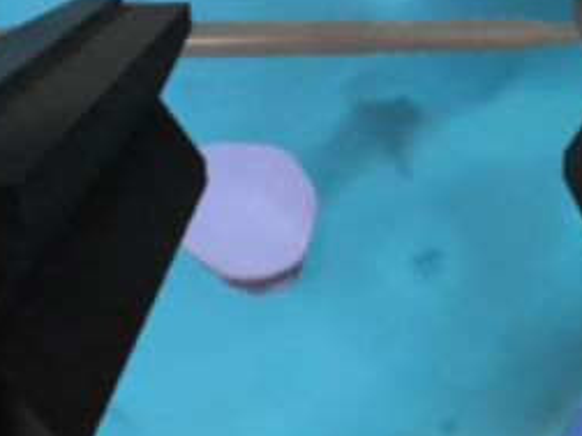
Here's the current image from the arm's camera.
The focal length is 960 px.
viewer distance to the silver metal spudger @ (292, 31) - 13.1 centimeters.
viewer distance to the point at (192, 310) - 13.5 centimeters.
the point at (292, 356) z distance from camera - 13.4 centimeters.
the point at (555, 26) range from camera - 13.1 centimeters.
